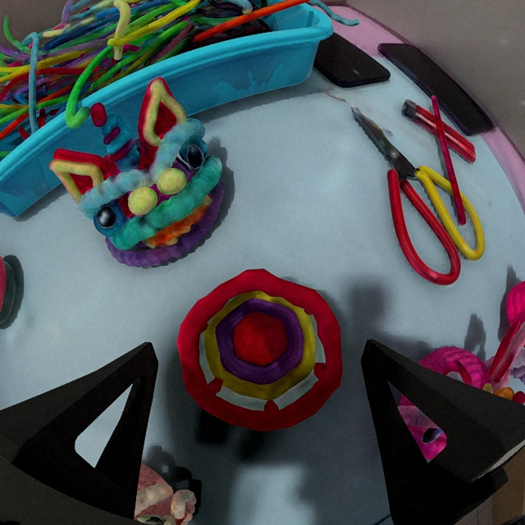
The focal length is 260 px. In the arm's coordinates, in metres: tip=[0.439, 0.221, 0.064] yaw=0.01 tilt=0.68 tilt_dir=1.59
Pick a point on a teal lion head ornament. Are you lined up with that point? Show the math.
Teal lion head ornament: pixel (157, 179)
Spot straight below the gripper: (260, 348)
Gap right in the picture: about -0.053 m
Gap up in the picture: about 0.088 m
Picture right, in the arm's axes = (cos(yaw), sin(yaw)) = (cos(0.01), sin(0.01)) = (1.000, 0.010)
Picture up, in the arm's axes = (-sin(yaw), cos(yaw)) = (-0.010, 1.000)
Move = gap right * picture right + gap up * picture up = -0.053 * (1.000, 0.010) + 0.088 * (-0.010, 1.000) = (-0.054, 0.087) m
New position = tip + move = (0.439, 0.221) + (-0.054, 0.087) = (0.385, 0.308) m
Distance to move = sqrt((-0.054)^2 + 0.087^2) = 0.102 m
Lined up (within 0.02 m)? 0.102 >= 0.02, so no
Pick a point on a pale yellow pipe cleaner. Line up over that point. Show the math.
Pale yellow pipe cleaner: pixel (121, 30)
Spot straight below the gripper: (260, 348)
Gap right in the picture: about -0.098 m
Gap up in the picture: about 0.206 m
Picture right, in the arm's axes = (cos(yaw), sin(yaw)) = (cos(0.01), sin(0.01)) = (1.000, 0.010)
Picture up, in the arm's axes = (-sin(yaw), cos(yaw)) = (-0.010, 1.000)
Move = gap right * picture right + gap up * picture up = -0.098 * (1.000, 0.010) + 0.206 * (-0.010, 1.000) = (-0.100, 0.205) m
New position = tip + move = (0.439, 0.221) + (-0.100, 0.205) = (0.339, 0.426) m
Distance to move = sqrt((-0.100)^2 + 0.205^2) = 0.228 m
Already lined up (within 0.02 m)? 0.228 >= 0.02, so no
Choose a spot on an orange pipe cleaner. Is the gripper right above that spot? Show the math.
Orange pipe cleaner: pixel (284, 6)
Spot straight below the gripper: (260, 348)
Gap right in the picture: about 0.024 m
Gap up in the picture: about 0.251 m
Picture right, in the arm's axes = (cos(yaw), sin(yaw)) = (cos(0.01), sin(0.01)) = (1.000, 0.010)
Picture up, in the arm's axes = (-sin(yaw), cos(yaw)) = (-0.010, 1.000)
Move = gap right * picture right + gap up * picture up = 0.024 * (1.000, 0.010) + 0.251 * (-0.010, 1.000) = (0.021, 0.251) m
New position = tip + move = (0.439, 0.221) + (0.021, 0.251) = (0.460, 0.472) m
Distance to move = sqrt(0.021^2 + 0.251^2) = 0.252 m
Lined up (within 0.02 m)? 0.252 >= 0.02, so no
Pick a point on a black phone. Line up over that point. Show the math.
Black phone: pixel (467, 123)
Spot straight below the gripper: (260, 348)
Gap right in the picture: about 0.233 m
Gap up in the picture: about 0.205 m
Picture right, in the arm's axes = (cos(yaw), sin(yaw)) = (cos(0.01), sin(0.01)) = (1.000, 0.010)
Picture up, in the arm's axes = (-sin(yaw), cos(yaw)) = (-0.010, 1.000)
Move = gap right * picture right + gap up * picture up = 0.233 * (1.000, 0.010) + 0.205 * (-0.010, 1.000) = (0.231, 0.207) m
New position = tip + move = (0.439, 0.221) + (0.231, 0.207) = (0.670, 0.428) m
Distance to move = sqrt(0.231^2 + 0.207^2) = 0.310 m
Already lined up (within 0.02 m)? 0.310 >= 0.02, so no
